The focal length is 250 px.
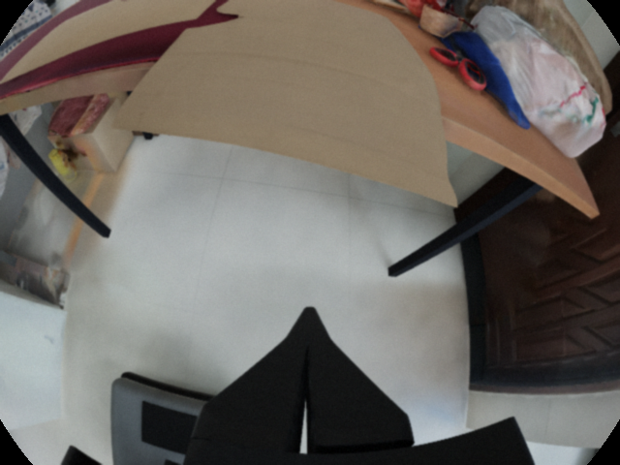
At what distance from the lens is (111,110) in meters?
0.812

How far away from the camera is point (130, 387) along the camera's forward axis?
52.5cm

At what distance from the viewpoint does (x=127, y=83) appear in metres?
0.160

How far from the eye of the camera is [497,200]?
1.607 ft

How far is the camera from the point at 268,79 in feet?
0.499

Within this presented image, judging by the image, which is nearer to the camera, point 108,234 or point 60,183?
point 60,183

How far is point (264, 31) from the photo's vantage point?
190 millimetres

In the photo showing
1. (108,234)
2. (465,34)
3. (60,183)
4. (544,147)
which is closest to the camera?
(544,147)

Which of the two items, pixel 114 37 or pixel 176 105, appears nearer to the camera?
pixel 176 105

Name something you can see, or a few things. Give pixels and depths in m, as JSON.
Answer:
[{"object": "white plastic bag", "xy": [555, 103], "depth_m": 0.212}, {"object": "blue folded cloth", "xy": [488, 61], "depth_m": 0.256}, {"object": "red handled scissors", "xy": [480, 85], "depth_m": 0.236}]

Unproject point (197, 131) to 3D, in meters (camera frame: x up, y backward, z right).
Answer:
(0.058, -0.125, -0.065)

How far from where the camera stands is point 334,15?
0.245 metres

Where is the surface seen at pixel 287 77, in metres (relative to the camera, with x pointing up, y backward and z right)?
(0.112, -0.156, -0.016)

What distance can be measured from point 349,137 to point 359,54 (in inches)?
5.15

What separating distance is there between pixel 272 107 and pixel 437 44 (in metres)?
0.395

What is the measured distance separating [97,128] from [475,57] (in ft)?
4.274

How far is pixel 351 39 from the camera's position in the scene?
213 mm

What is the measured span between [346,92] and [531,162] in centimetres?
25.1
